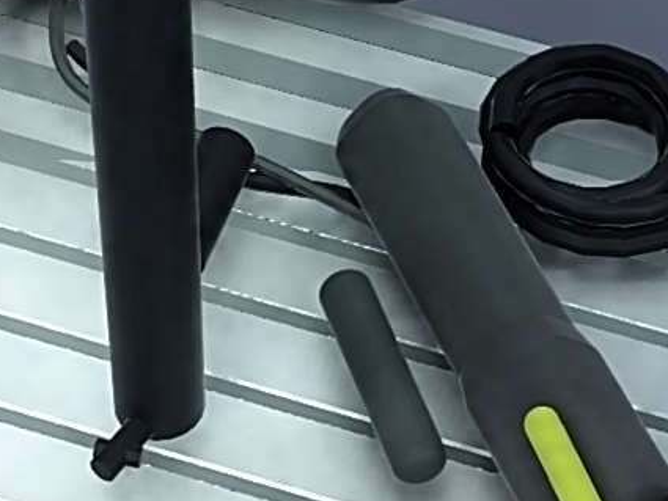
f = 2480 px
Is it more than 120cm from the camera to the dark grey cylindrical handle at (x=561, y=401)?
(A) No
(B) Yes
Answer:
A
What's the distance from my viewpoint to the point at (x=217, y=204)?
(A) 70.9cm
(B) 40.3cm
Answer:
A
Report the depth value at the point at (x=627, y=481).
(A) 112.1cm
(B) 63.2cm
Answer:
B
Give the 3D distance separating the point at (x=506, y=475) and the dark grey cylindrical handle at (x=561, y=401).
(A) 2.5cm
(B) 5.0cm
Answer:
A
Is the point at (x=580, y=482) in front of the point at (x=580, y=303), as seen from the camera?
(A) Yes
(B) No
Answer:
A
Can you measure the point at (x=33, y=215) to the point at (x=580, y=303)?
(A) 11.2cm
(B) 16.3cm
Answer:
B
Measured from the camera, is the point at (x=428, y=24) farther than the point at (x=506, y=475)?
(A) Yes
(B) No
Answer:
A
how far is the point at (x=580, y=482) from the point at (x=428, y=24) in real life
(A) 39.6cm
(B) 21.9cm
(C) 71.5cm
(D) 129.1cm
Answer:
B
